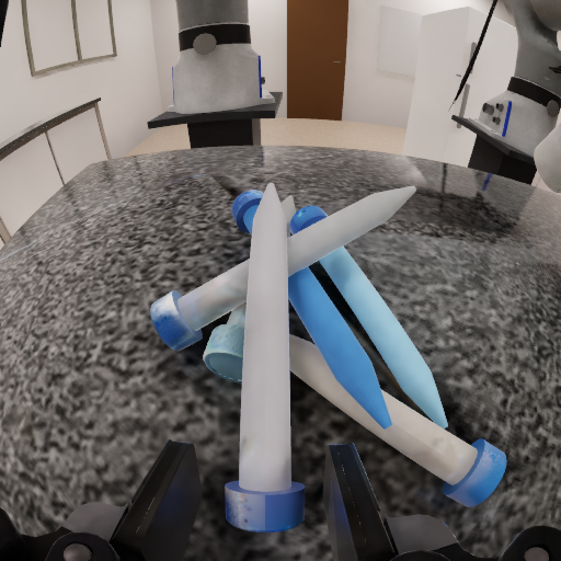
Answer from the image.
What's the camera depth reading for the spot at (195,267)? Answer in a sentence.
=> The spot at (195,267) sits 14.2 centimeters from the camera.
Looking at the image, how far left or right of the fingertips is the spot at (147,278)? Answer in a sentence.
=> To line the gripper up with the spot at (147,278), it needs to move 6.5 centimeters to the left.
Which direction and how far sideways to align the fingertips with the spot at (195,267)? Answer in a sentence.
=> To be in line with the spot at (195,267), the fingertips should slide 3.9 centimeters to the left.
Compute the left/right, up/down and forward/back components of the move to the spot at (175,195), in the hand frame. Answer in a sentence.
=> Along the gripper's own axes, the spot at (175,195) is offset from the fingertips by 7.6 centimeters to the left, 11.4 centimeters up and 14.0 centimeters forward.
Up or down, and how much, to bring the fingers in line with the spot at (195,267) in the wrist camera picture? Answer in a sentence.
=> The vertical component of the spot at (195,267)'s offset from the gripper axis, in the wrist image, is 5.6 centimeters up.
How far does the hand need to go straight ahead to be even with the spot at (147,278)? Answer in a sentence.
=> Projected onto the approach axis, the distance from the fingertips to the spot at (147,278) comes to 7.4 centimeters.
Vertically, in the tool's frame, how far is it from the tool tip's line to the spot at (147,278)? Answer in a sentence.
=> The gripper's vertical error to the spot at (147,278), expressed in its own frame, is 5.1 centimeters up.
